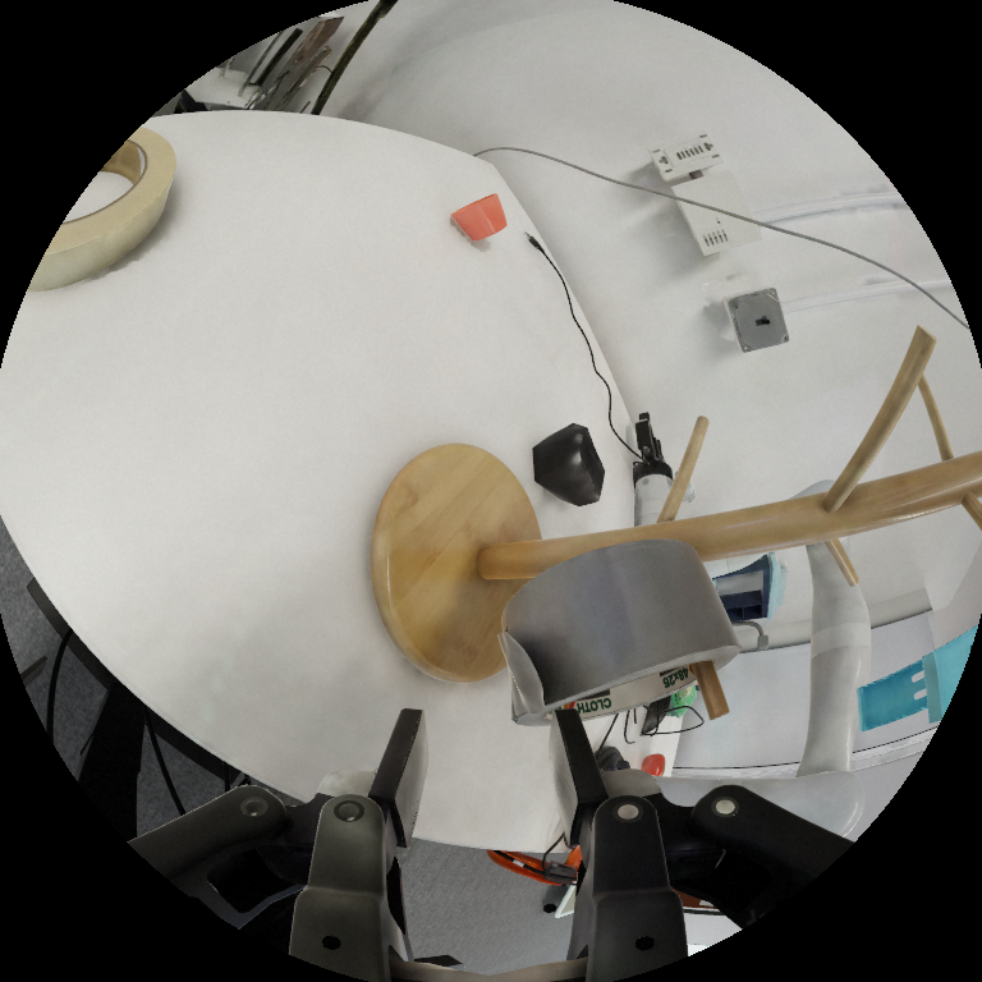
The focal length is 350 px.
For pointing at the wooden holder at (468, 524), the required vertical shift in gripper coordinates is up.
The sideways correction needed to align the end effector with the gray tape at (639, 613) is 4.8 centimetres right.
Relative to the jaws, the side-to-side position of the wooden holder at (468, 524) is 1.4 centimetres left.
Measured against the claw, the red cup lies left.
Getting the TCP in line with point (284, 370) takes 10.8 centimetres left and 13.5 centimetres up.
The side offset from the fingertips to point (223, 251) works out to 14.9 centimetres left.
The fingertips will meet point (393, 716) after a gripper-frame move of 5.5 centimetres left, 5.5 centimetres down and 7.7 centimetres forward.
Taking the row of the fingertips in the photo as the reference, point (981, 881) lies below it.
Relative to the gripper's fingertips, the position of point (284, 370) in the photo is higher.
